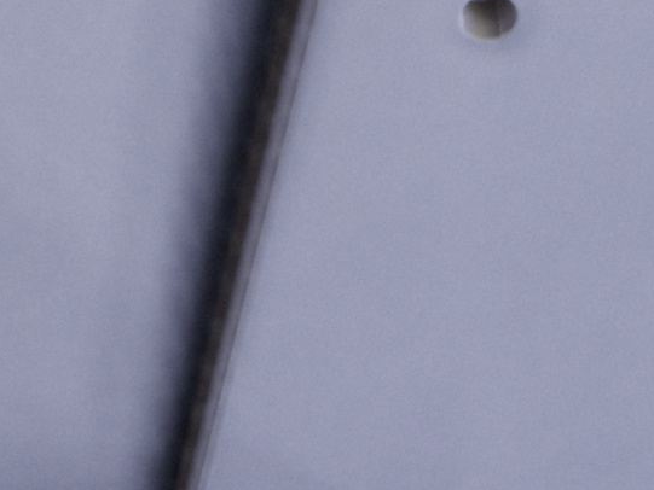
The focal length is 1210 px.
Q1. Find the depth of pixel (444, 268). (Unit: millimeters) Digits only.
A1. 90

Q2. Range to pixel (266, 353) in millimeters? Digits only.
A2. 97

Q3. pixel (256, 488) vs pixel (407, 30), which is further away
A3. pixel (256, 488)

